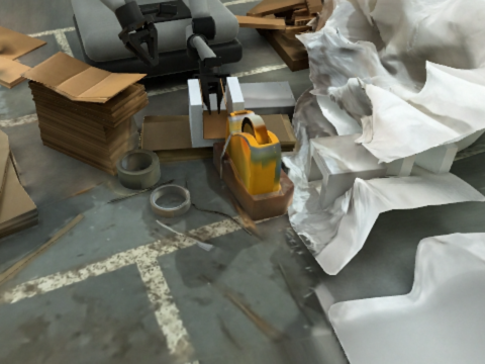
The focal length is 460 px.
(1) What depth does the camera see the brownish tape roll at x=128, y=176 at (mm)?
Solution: 1072 millimetres
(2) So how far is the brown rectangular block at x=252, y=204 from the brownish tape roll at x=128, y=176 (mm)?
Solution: 299 millimetres
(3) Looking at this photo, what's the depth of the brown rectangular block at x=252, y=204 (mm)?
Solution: 989 millimetres
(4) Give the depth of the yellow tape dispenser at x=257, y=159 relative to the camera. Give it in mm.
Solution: 923 millimetres
